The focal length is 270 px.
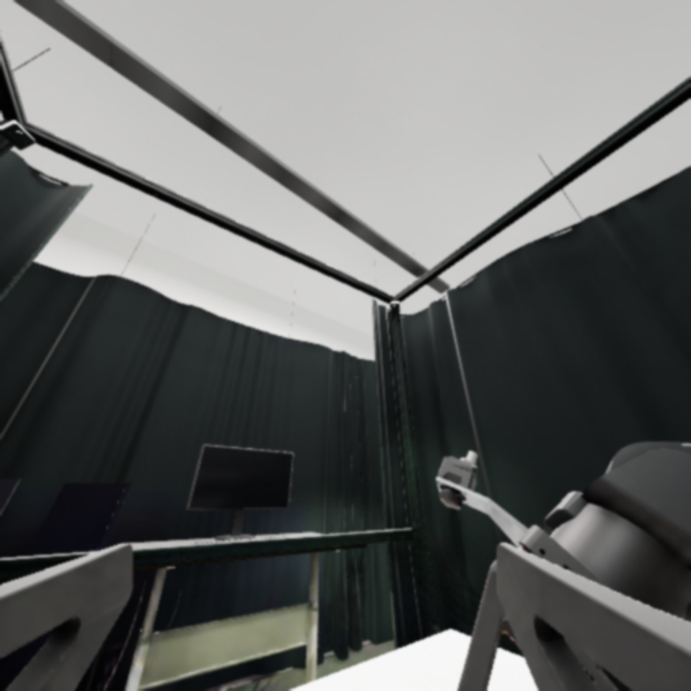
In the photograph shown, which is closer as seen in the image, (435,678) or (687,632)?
(687,632)

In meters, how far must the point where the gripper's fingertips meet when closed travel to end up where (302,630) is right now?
1.908

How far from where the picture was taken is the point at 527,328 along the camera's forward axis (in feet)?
4.933

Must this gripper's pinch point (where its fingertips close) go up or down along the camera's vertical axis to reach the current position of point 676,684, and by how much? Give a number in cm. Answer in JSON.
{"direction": "up", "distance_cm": 1.7}

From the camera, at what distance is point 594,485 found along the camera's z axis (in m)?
0.166

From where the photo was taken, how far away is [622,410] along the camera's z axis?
3.663 feet

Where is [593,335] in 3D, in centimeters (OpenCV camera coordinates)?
(116.6, -4.8, 128.3)

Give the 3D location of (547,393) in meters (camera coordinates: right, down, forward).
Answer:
(0.989, 0.235, 1.335)

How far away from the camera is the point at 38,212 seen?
124.1 centimetres

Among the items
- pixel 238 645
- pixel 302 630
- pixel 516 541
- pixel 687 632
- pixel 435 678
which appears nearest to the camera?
pixel 687 632

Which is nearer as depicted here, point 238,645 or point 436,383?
point 238,645

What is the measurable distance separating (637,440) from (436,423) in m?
0.948

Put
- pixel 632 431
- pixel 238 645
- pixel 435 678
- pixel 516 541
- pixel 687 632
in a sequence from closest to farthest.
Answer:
1. pixel 687 632
2. pixel 516 541
3. pixel 435 678
4. pixel 632 431
5. pixel 238 645

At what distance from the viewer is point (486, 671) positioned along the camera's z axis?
12.7cm

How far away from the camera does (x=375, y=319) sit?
203.4cm

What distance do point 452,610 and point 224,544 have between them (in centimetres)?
129.1

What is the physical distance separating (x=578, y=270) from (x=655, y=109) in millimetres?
656

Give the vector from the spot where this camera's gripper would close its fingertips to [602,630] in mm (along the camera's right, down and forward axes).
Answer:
(50, -14, -30)

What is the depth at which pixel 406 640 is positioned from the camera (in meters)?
1.232

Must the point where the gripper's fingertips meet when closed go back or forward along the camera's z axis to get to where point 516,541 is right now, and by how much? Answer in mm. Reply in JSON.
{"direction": "forward", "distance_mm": 120}

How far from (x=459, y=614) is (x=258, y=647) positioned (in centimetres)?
99.6

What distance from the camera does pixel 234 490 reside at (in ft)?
4.840

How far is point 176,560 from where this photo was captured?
0.847 meters

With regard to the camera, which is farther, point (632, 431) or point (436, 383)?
point (436, 383)

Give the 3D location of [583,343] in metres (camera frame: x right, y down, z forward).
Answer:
(1.126, -0.010, 1.287)

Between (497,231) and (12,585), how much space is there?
1824 mm

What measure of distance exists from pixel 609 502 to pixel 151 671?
174.1cm
